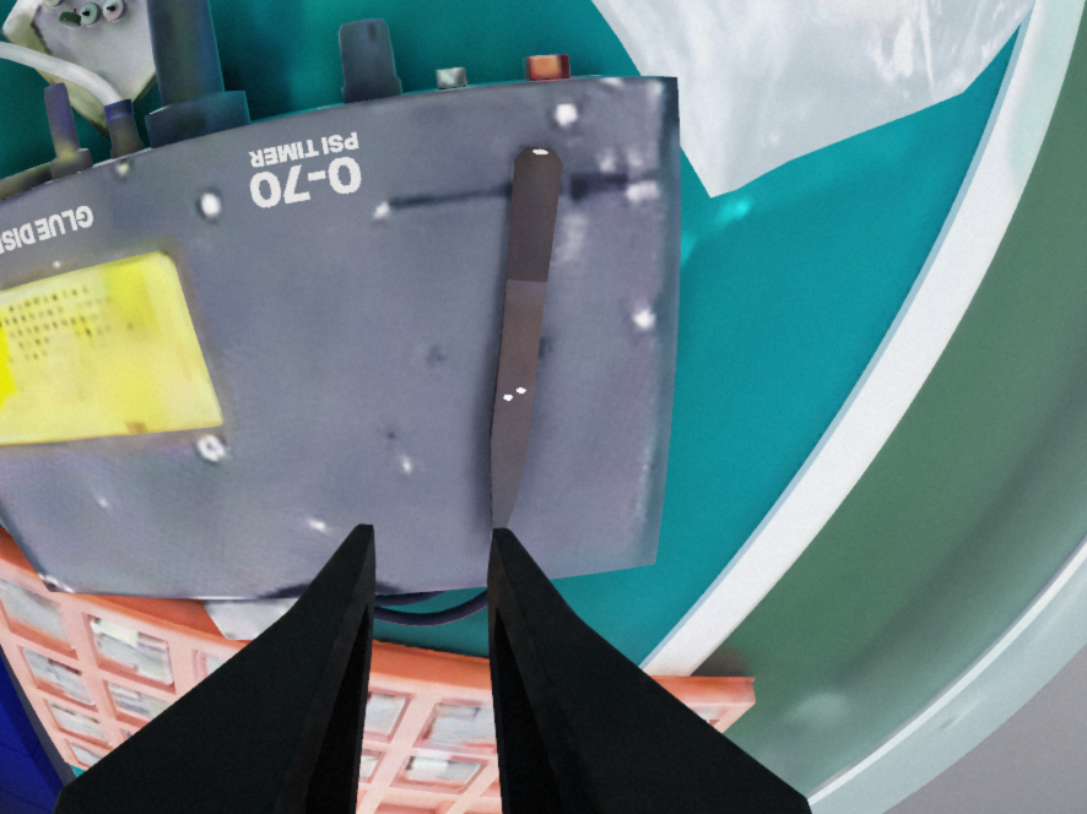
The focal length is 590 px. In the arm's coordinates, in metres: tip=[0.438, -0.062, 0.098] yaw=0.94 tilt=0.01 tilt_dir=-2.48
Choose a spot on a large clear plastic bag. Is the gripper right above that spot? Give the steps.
Large clear plastic bag: at (755, 15)
Going straight down, the gripper lands at: (436, 413)
Error right in the image ≈ 0.078 m
Error up in the image ≈ 0.110 m
Image right, in the arm's axes = (cos(yaw), sin(yaw)) = (cos(0.94), sin(0.94)) = (0.590, 0.808)
Image up, in the arm's axes = (-sin(yaw), cos(yaw)) = (-0.808, 0.590)
Move = error right · image right + error up · image up = 0.078 · (0.590, 0.808) + 0.110 · (-0.808, 0.590) = (-0.043, 0.128) m
Target = tip + move = (0.438, -0.062) + (-0.043, 0.128) = (0.395, 0.066) m
Distance to move = √((-0.043)² + 0.128²) = 0.135 m
Lined up (within 0.02 m)? 0.135 ≥ 0.02, so no
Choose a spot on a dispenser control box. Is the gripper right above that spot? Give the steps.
Dispenser control box: at (178, 362)
Going straight down, the gripper lands at: (436, 413)
Error right in the image ≈ -0.067 m
Error up in the image ≈ 0.013 m
Image right, in the arm's axes = (cos(yaw), sin(yaw)) = (cos(0.94), sin(0.94)) = (0.590, 0.808)
Image up, in the arm's axes = (-sin(yaw), cos(yaw)) = (-0.808, 0.590)
Move = error right · image right + error up · image up = -0.067 · (0.590, 0.808) + 0.013 · (-0.808, 0.590) = (-0.050, -0.046) m
Target = tip + move = (0.438, -0.062) + (-0.050, -0.046) = (0.388, -0.108) m
Distance to move = √((-0.050)² + (-0.046)²) = 0.068 m
Lined up (within 0.02 m)? 0.068 ≥ 0.02, so no
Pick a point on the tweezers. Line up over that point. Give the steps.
Tweezers: at (525, 265)
Going straight down, the gripper lands at: (436, 413)
Error right in the image ≈ 0.019 m
Error up in the image ≈ 0.042 m
Image right, in the arm's axes = (cos(yaw), sin(yaw)) = (cos(0.94), sin(0.94)) = (0.590, 0.808)
Image up, in the arm's axes = (-sin(yaw), cos(yaw)) = (-0.808, 0.590)
Move = error right · image right + error up · image up = 0.019 · (0.590, 0.808) + 0.042 · (-0.808, 0.590) = (-0.023, 0.040) m
Target = tip + move = (0.438, -0.062) + (-0.023, 0.040) = (0.415, -0.022) m
Distance to move = √((-0.023)² + 0.040²) = 0.046 m
Lined up already (within 0.02 m)? 0.046 ≥ 0.02, so no
